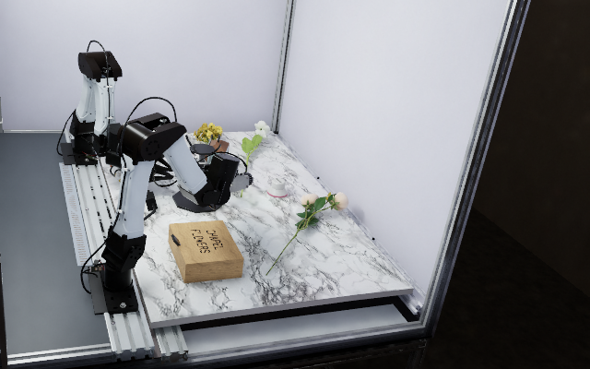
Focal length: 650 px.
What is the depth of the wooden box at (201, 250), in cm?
171.6
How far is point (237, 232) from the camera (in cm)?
189.4
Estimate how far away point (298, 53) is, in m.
2.483
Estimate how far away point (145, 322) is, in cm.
148.6
